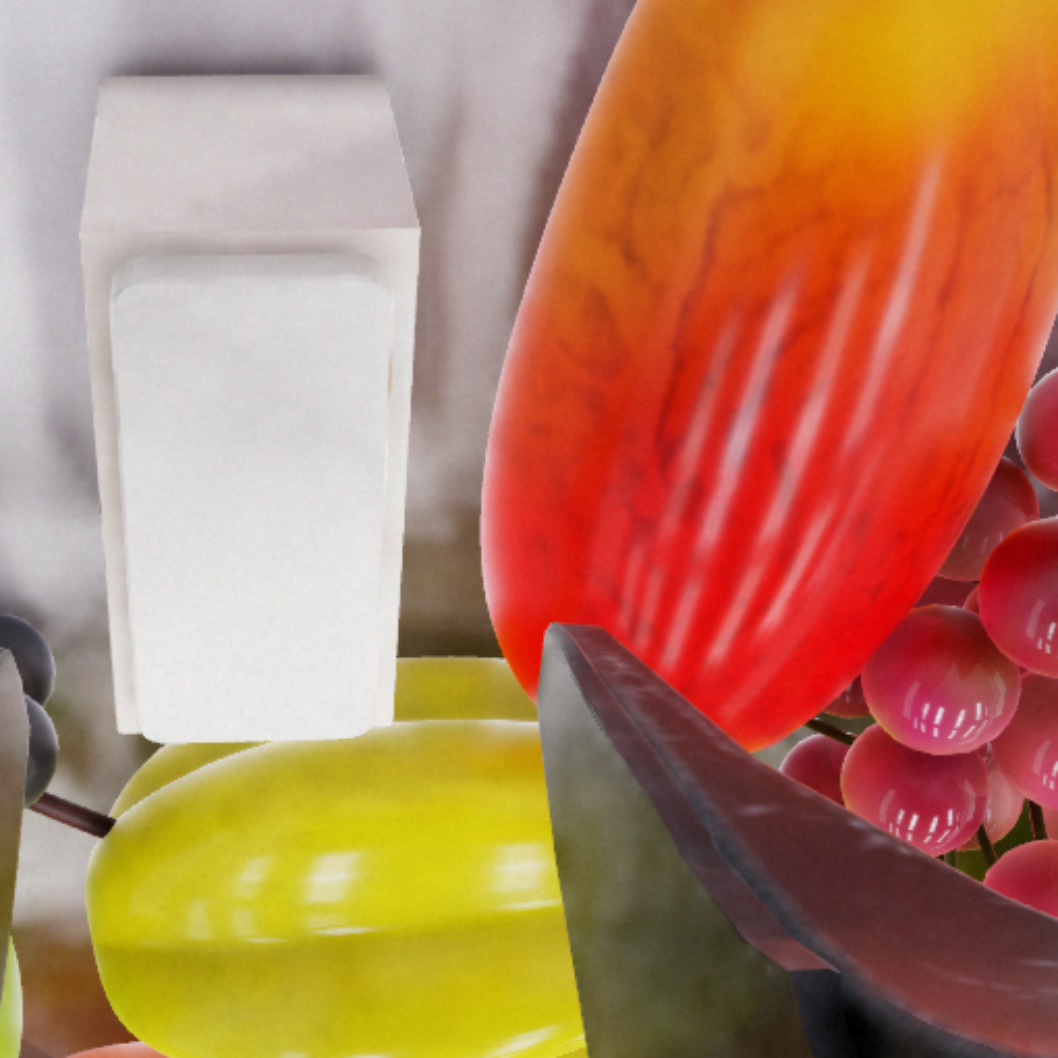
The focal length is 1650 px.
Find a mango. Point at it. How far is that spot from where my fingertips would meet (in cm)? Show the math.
Where the fingertips would meet: pixel (275, 621), depth ≈ 14.1 cm
Mango: pixel (822, 48), depth ≈ 14.1 cm
Forward = object depth - fingertip depth = 14.1 - 14.1 = 0.0 cm
Right of the fingertips ≈ 4.7 cm
Down from the fingertips ≈ -4.9 cm
Total distance = √(forward² + right² + down²) = √(0.0² + 4.7² + (-4.9)²) = 6.8 cm
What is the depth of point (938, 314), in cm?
15.1
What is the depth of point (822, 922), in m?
0.081
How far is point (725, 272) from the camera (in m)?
0.151
